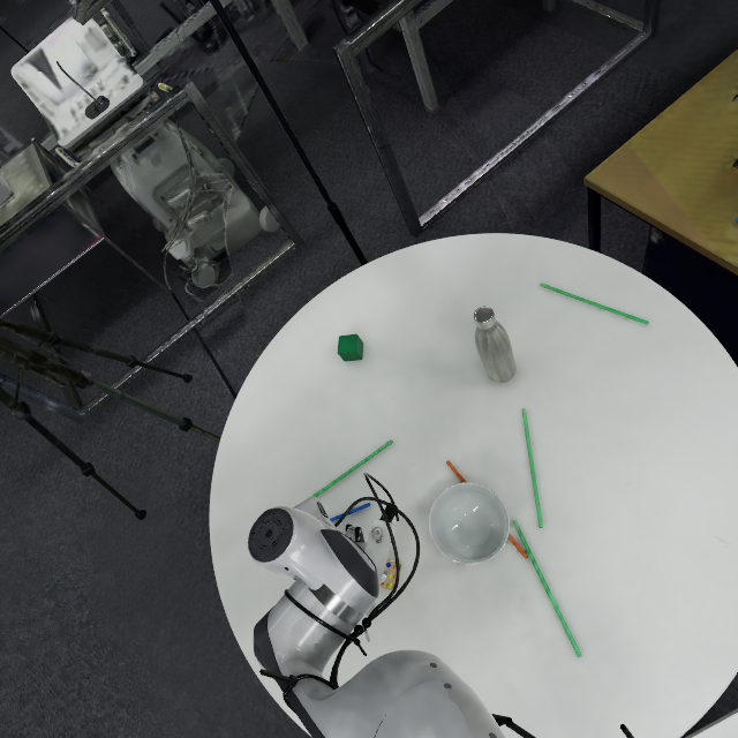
Between the green cube at pixel (349,352) and the white bowl at pixel (459,519), the one closer to the camera is the white bowl.
Between pixel (137,573) and the grey metal bottle at pixel (492,356), the one closer to the camera is the grey metal bottle at pixel (492,356).
Between pixel (725,618) and pixel (137,379), the one closer to the camera is pixel (725,618).
Between pixel (683,358) and pixel (141,596), the one closer to the camera is pixel (683,358).
Between pixel (494,640) and pixel (691,200), the one closer to the camera is pixel (494,640).
The real-world distance between the green cube at pixel (349,352) and pixel (137,379) is approximately 166.9 centimeters.
